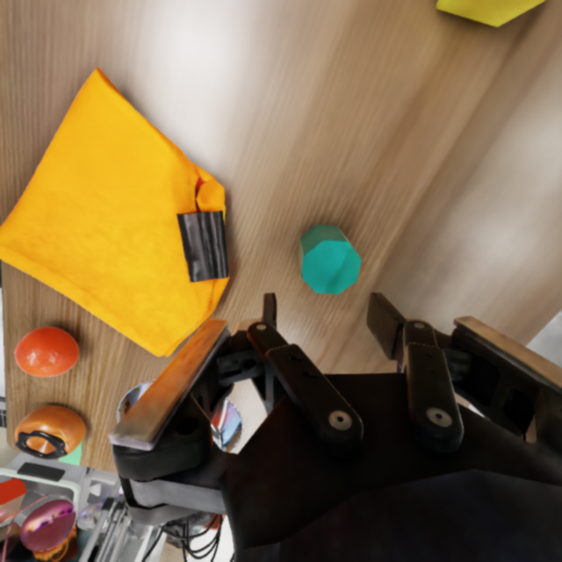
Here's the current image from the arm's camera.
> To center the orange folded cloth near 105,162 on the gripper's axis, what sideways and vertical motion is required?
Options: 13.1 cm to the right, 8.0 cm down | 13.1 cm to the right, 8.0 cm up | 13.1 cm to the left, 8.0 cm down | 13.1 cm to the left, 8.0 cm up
13.1 cm to the left, 8.0 cm up
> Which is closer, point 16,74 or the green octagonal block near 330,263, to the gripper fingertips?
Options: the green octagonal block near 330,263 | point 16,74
the green octagonal block near 330,263
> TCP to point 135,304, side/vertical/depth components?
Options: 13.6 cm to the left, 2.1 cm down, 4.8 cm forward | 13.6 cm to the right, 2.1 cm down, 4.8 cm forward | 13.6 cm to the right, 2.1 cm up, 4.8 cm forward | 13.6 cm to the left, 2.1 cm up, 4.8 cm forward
13.6 cm to the left, 2.1 cm down, 4.8 cm forward
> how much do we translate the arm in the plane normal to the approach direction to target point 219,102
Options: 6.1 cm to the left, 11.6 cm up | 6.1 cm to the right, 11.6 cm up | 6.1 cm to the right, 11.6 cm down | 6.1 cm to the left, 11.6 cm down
6.1 cm to the left, 11.6 cm up
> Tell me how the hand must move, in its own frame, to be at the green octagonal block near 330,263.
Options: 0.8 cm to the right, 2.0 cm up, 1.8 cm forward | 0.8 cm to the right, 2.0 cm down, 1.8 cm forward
0.8 cm to the right, 2.0 cm up, 1.8 cm forward
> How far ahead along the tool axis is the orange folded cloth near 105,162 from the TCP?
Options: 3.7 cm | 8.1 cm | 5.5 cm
3.7 cm
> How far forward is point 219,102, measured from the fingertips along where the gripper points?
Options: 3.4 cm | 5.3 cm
5.3 cm
